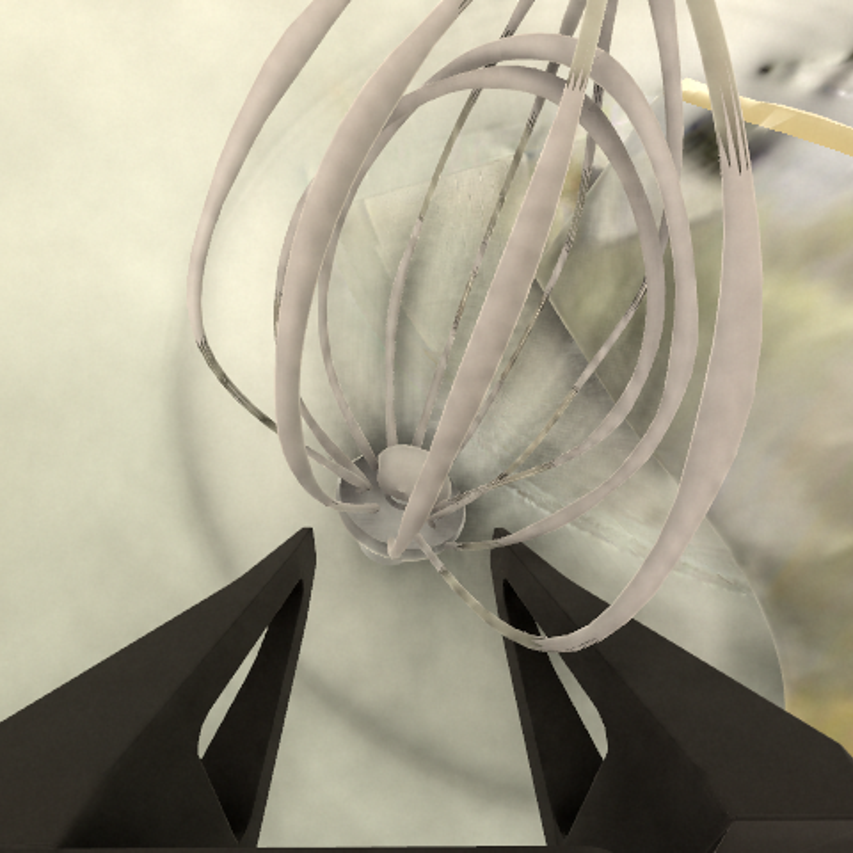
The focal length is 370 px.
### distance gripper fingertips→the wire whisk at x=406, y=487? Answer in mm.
About 17 millimetres

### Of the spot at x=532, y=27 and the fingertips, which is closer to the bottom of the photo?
The fingertips

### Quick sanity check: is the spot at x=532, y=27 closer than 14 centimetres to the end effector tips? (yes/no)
No

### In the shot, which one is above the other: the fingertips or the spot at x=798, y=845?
The fingertips

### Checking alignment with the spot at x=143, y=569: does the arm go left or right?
Left

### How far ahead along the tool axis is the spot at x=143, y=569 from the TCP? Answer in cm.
About 1.4 centimetres

